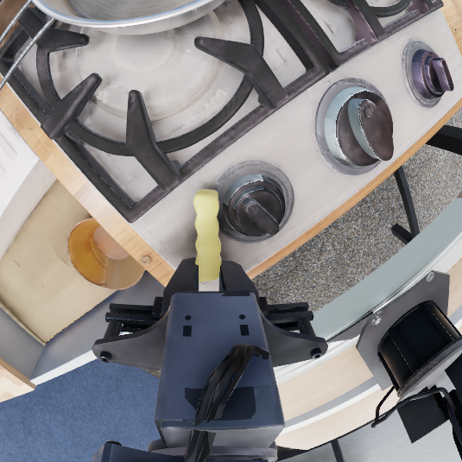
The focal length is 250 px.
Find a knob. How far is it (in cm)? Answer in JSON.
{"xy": [254, 205], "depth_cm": 11.9}
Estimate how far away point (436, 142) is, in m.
0.308
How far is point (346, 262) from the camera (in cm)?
82.7
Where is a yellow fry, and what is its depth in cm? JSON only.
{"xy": [212, 250], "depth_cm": 13.5}
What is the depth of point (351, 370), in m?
0.258
